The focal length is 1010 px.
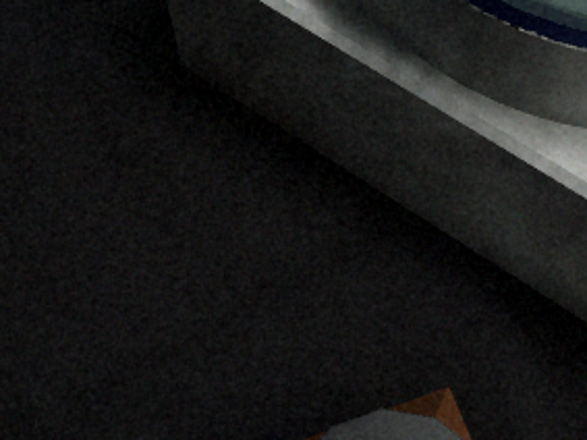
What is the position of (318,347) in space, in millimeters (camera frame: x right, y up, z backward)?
(6, -31, -242)

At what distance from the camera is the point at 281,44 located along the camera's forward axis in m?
0.23

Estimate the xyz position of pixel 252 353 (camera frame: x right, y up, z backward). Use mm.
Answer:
(-10, -32, -242)

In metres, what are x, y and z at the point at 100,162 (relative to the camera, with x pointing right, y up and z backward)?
(-0.050, 0.015, -0.265)

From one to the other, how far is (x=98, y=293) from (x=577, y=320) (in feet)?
0.39

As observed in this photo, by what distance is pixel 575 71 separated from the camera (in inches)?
7.32

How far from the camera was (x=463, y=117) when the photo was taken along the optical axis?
0.20 meters

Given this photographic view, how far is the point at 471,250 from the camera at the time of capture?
0.25 meters

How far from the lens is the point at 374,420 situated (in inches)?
6.52

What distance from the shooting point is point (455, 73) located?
205 millimetres

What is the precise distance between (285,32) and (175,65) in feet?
0.20

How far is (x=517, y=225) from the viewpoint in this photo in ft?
0.73

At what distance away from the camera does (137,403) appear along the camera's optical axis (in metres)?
0.24

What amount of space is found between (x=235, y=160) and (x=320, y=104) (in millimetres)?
34

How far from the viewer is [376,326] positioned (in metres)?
0.24
